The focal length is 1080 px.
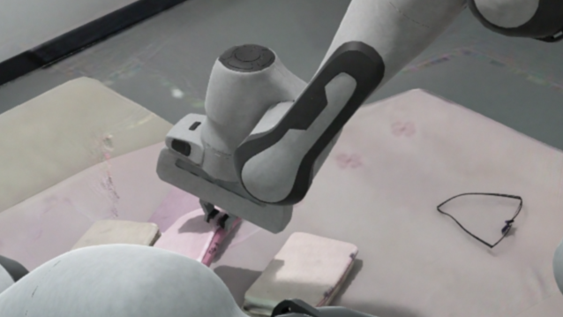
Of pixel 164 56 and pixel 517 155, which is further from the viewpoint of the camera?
pixel 164 56

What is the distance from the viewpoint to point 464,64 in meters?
3.184

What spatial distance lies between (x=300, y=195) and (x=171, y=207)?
548mm

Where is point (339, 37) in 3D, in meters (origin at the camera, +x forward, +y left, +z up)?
(1.209, -0.065, 0.135)

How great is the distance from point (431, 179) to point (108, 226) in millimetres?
577

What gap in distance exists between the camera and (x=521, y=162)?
1.926 metres

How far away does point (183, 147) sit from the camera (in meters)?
1.444

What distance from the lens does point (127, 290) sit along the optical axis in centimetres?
58.3

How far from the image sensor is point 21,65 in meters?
3.245

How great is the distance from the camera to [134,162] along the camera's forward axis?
2.005 meters

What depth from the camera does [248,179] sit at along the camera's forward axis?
50.87 inches

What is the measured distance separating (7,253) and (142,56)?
63.49 inches

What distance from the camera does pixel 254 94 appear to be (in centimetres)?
134.1

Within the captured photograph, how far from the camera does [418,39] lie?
119.2 cm

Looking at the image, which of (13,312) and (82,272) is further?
(13,312)

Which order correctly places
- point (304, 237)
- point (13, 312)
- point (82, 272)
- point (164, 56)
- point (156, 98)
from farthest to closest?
point (164, 56)
point (156, 98)
point (304, 237)
point (13, 312)
point (82, 272)

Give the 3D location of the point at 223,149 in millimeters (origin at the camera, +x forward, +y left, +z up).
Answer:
(1396, 75, 11)

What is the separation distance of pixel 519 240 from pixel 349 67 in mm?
676

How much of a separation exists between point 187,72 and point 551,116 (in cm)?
107.1

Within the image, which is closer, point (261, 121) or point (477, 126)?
point (261, 121)

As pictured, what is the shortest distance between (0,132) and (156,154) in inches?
13.44

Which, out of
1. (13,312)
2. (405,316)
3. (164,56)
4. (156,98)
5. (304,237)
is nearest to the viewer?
(13,312)

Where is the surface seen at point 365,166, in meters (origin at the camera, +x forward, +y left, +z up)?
(1.947, -0.152, -0.014)
